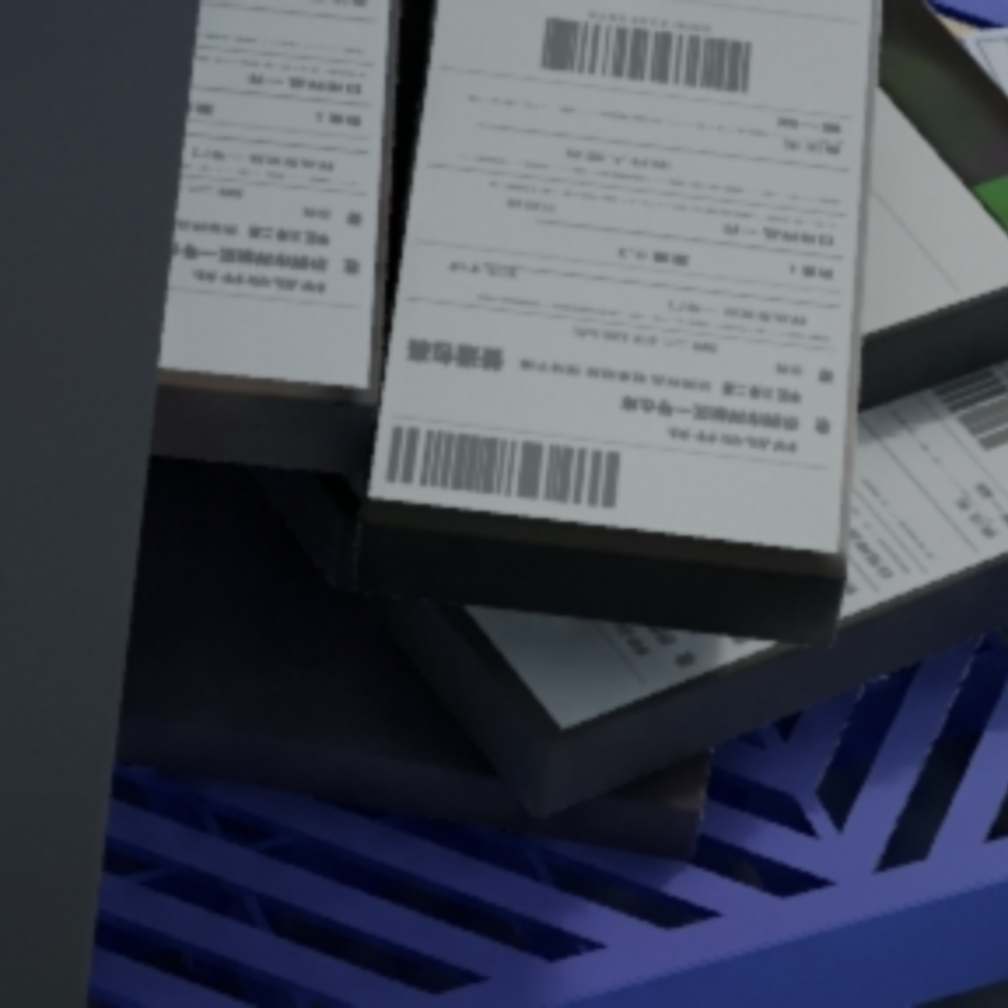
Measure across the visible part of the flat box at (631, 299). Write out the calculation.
Physical size ≈ 7.9 cm
Endpoints: (396, 274), (860, 325)
Size in pixels = √((860 - 396)² + (325 - 274)²) = 467 px
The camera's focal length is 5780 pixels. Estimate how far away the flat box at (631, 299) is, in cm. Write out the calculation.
Distance from the camera = focal length · physical size / size in pixels = 5780 · 7.9 / 467 = 97.8 cm
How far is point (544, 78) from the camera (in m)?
1.013
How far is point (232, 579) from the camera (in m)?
1.008
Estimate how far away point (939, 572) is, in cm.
100.4
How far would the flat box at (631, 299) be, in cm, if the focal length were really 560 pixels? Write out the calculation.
Distance from the camera = focal length · physical size / size in pixels = 560 · 7.9 / 467 = 9.5 cm
